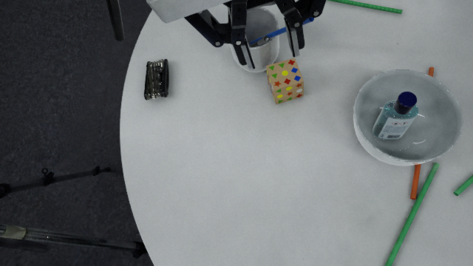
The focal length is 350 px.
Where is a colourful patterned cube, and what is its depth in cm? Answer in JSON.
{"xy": [287, 83], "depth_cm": 60.0}
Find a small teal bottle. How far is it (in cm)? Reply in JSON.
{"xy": [400, 124], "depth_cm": 52.6}
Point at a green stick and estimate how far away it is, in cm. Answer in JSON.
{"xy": [379, 7], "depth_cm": 69.4}
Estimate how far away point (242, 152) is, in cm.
62.0
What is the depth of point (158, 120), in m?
0.673
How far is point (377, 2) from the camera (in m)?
0.709
